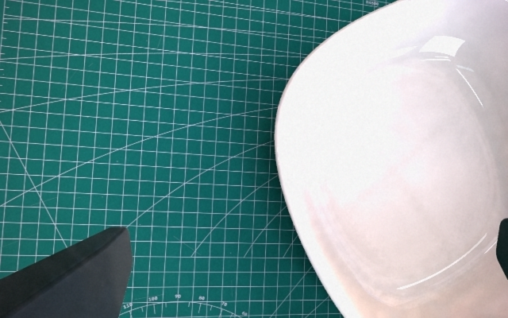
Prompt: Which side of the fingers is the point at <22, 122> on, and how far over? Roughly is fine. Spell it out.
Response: Left sixteen centimetres

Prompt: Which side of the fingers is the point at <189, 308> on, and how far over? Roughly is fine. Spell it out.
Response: Left six centimetres

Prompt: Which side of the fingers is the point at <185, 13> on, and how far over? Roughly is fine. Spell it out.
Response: Left seven centimetres

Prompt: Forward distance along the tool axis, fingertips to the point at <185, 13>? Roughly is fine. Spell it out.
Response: Twenty-four centimetres

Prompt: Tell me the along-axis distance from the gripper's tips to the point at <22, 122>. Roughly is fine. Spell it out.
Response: Eighteen centimetres

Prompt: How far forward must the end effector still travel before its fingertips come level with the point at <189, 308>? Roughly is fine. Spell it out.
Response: Sixteen centimetres

